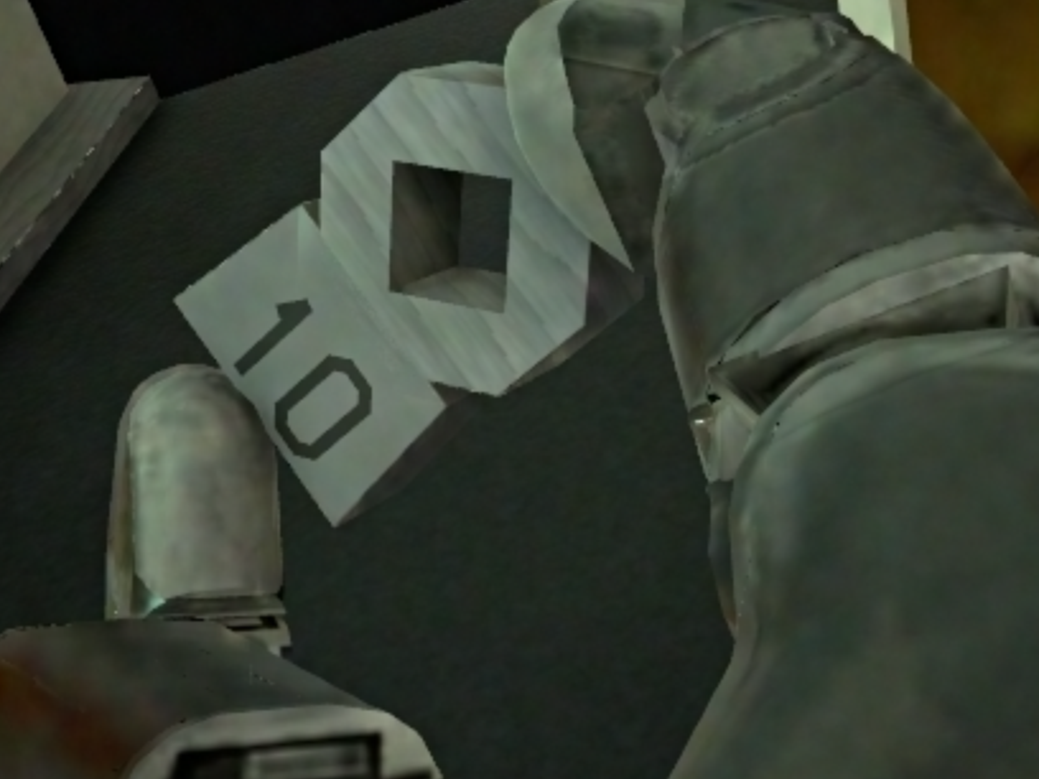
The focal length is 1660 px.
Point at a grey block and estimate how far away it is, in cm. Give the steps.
Position in the image: (342, 398)
Opposite edges: (321, 174), (498, 396)
Size in the image = sqrt((498 - 321)^2 + (396 - 174)^2) = 284 px
Actual size: about 2.4 cm
Distance from the camera = focal length * actual size / size in the image = 1660 * 2.4 / 284 = 14.0 cm
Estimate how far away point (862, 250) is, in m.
0.084
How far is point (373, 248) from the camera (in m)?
0.141
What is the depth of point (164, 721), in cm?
7.1
